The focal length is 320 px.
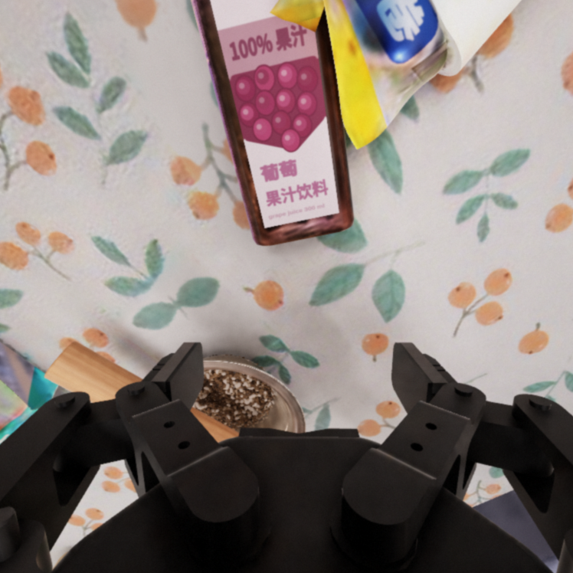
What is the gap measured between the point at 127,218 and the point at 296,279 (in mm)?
126

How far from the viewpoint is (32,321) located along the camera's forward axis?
0.846ft

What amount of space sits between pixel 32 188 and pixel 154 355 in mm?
148

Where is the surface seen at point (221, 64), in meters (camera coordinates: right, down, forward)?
(-0.030, -0.104, 0.152)

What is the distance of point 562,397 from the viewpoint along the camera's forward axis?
0.991 ft

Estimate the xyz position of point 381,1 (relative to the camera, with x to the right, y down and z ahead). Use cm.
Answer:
(4.1, -12.3, 13.9)

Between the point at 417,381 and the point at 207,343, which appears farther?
the point at 207,343

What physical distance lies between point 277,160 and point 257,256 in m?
0.081

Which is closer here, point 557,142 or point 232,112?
point 232,112

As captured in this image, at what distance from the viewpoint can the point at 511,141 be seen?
0.204 m

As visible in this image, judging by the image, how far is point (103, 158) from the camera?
20.7cm

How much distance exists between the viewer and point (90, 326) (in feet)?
0.854

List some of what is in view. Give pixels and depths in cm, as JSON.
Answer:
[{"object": "steel bowl", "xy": [289, 409], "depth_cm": 24.7}]

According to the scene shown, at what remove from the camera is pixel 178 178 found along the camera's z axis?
0.696 feet

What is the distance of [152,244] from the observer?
0.231m

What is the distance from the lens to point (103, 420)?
9.4 centimetres

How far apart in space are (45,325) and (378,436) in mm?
313

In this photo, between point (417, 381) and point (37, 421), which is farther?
point (417, 381)
